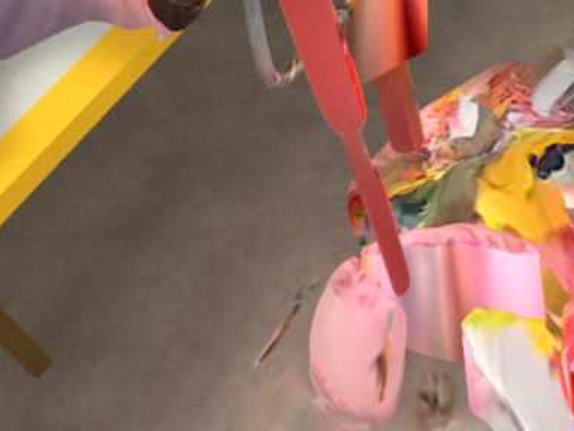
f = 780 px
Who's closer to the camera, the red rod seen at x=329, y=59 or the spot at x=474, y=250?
the red rod seen at x=329, y=59
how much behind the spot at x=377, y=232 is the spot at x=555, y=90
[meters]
~0.39 m
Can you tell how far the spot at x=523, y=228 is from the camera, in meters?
~1.23 m
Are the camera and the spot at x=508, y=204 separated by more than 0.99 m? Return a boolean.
true
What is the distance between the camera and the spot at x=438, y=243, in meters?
~1.22 m
